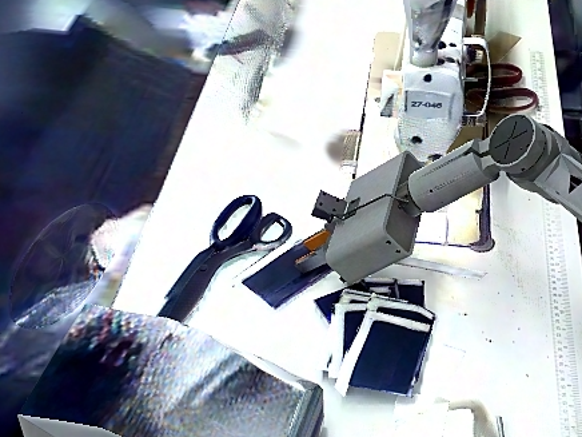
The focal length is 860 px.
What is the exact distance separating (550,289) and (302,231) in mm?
304

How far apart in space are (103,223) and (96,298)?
116 mm

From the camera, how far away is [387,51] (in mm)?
1351

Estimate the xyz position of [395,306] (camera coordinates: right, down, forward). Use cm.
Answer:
(11.6, 9.7, 94.3)

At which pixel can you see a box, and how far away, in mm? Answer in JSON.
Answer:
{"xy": [128, 421], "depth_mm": 698}

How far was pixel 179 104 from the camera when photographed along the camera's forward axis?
1.273 m

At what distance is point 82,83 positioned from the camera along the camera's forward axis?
4.308 ft

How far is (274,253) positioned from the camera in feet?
3.359

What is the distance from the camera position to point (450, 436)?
0.820 meters

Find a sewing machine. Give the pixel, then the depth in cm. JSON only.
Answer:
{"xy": [437, 32], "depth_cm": 89.0}

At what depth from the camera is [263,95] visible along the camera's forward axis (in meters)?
1.265

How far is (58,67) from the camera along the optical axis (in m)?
1.344

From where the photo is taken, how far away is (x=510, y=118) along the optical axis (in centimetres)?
81.9

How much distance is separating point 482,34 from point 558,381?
22.53 inches

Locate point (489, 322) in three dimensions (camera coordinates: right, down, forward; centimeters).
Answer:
(22.2, 11.7, 94.2)
